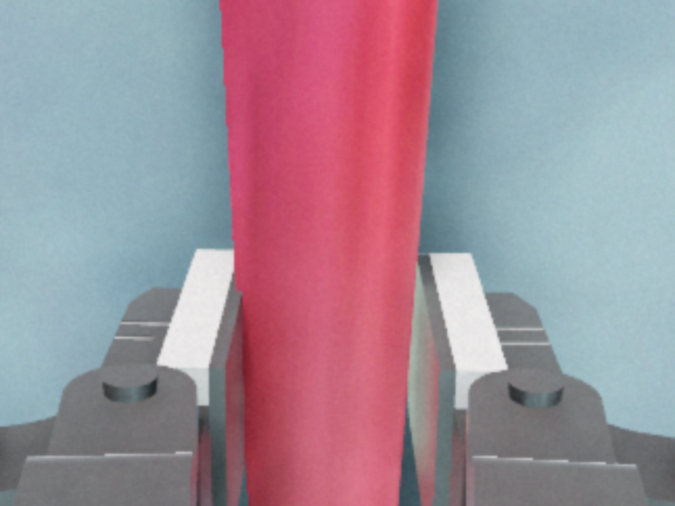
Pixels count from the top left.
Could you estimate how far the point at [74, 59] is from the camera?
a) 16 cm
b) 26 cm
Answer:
a) 16 cm
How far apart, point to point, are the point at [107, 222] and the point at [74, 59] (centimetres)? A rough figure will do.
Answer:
2 cm
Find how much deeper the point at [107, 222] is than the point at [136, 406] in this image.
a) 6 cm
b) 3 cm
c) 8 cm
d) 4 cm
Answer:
a) 6 cm
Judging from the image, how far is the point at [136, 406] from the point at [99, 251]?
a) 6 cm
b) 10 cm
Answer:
a) 6 cm
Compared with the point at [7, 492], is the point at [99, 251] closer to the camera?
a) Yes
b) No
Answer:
b) No
